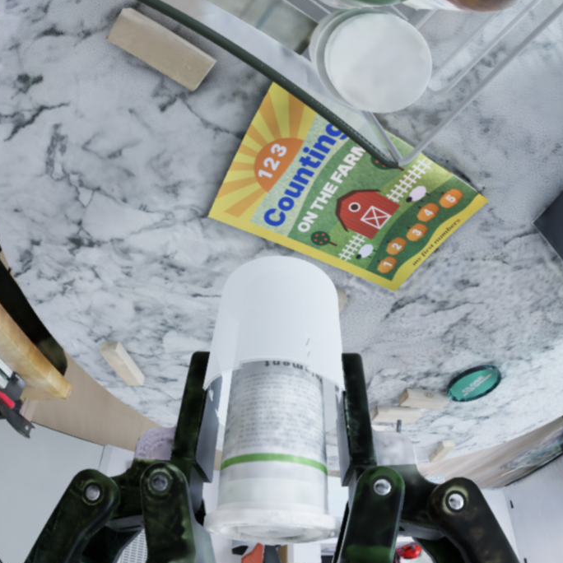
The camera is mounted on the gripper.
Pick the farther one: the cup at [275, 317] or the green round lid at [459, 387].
The green round lid is farther.
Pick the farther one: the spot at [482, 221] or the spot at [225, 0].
The spot at [482, 221] is farther.
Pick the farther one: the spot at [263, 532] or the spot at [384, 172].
The spot at [384, 172] is farther.
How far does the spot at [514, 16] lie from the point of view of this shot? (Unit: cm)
I'd say 18.4 cm.
